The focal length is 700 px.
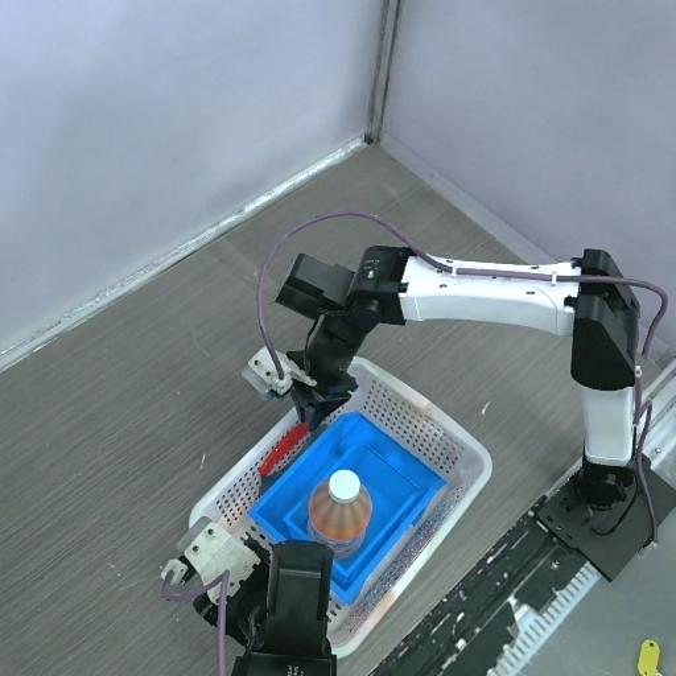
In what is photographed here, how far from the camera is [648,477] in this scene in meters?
1.044

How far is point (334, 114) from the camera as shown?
1.340 metres

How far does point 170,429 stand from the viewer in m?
1.057

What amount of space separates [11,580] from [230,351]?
1.469ft

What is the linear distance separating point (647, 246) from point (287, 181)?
670 millimetres

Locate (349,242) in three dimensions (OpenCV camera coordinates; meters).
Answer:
(0.020, -0.175, 1.271)

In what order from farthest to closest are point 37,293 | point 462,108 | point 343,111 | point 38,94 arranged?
point 343,111
point 462,108
point 37,293
point 38,94

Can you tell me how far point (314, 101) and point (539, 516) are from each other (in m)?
0.810

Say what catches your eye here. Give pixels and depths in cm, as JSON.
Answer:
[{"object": "juice bottle", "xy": [329, 507], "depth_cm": 84.1}, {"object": "yellow key", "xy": [646, 663], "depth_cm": 91.3}]

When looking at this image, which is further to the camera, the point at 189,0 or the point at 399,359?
the point at 399,359

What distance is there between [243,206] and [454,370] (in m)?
0.518

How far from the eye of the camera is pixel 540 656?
91.4cm

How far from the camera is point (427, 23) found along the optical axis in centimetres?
118.7

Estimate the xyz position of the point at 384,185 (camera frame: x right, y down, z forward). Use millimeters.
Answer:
(91, -296, 1352)

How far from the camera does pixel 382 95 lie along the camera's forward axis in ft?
4.419

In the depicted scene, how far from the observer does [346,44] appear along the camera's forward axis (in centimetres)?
122.4

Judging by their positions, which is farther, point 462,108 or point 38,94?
point 462,108

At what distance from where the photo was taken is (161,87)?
99.9 cm
